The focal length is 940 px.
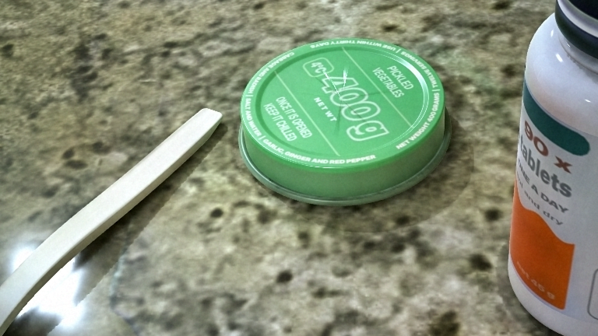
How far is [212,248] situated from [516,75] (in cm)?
13.2

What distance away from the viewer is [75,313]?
0.931ft

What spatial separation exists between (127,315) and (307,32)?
150 mm

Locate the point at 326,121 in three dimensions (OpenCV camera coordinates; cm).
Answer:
(0.9, -1.5, 31.4)

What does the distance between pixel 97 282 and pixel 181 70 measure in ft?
0.353

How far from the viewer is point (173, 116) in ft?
1.143

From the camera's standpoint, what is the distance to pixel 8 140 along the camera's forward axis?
347 mm

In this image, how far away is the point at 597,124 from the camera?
0.678ft

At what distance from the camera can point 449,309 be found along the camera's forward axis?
272 mm

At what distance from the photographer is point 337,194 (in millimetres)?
304

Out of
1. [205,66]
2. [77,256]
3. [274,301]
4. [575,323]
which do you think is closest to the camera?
[575,323]

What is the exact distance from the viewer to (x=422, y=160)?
309 mm

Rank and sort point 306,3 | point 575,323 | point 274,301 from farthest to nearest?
point 306,3 → point 274,301 → point 575,323

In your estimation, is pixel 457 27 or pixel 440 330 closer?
pixel 440 330

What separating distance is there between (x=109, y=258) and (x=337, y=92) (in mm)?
95

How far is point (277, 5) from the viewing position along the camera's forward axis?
1.299 feet

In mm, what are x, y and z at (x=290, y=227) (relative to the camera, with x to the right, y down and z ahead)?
(-3, 19, 302)

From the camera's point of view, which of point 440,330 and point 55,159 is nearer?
point 440,330

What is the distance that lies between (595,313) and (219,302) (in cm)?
10.7

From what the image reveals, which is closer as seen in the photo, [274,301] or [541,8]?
[274,301]

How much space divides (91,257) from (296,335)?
0.074 metres

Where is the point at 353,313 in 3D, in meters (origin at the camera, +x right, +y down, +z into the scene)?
(0.016, 0.043, 0.274)

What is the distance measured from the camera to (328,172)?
0.298 m
